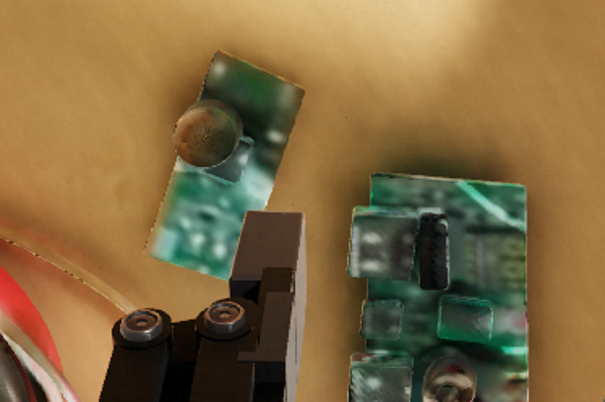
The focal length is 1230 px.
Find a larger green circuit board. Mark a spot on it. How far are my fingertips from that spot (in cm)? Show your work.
Where the fingertips would meet: at (475, 256), depth: about 17.8 cm
Larger green circuit board: at (416, 350), depth: about 25.7 cm
Forward = object depth - fingertip depth = 25.7 - 17.8 = 7.9 cm
Right of the fingertips: about -0.7 cm
Down from the fingertips: about 2.9 cm
Straight-line distance = sqrt(forward^2 + right^2 + down^2) = sqrt(7.9^2 + (-0.7)^2 + 2.9^2) = 8.4 cm
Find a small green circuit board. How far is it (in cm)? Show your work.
Position in the image: (226, 114)
Edges: (186, 267), (255, 66)
Size in the image = sqrt((255 - 186)^2 + (267 - 66)^2) = 213 px
Actual size: about 4.6 cm
Distance from the camera = focal length * actual size / size in the image = 1230 * 4.6 / 213 = 26.6 cm
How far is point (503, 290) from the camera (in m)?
0.253
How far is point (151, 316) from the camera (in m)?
0.148
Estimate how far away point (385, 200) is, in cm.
24.7
